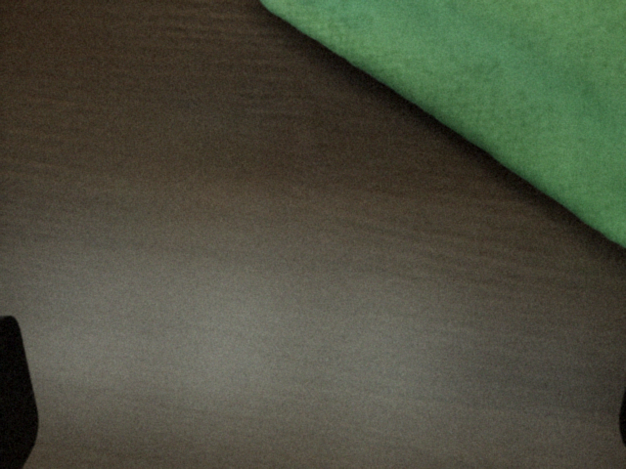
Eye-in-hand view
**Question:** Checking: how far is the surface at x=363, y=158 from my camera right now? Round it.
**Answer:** ~19cm

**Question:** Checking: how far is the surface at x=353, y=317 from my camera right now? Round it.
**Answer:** ~19cm

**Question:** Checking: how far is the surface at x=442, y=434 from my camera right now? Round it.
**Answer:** ~20cm

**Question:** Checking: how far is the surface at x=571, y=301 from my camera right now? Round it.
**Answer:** ~19cm

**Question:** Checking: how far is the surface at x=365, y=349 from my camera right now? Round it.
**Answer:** ~19cm

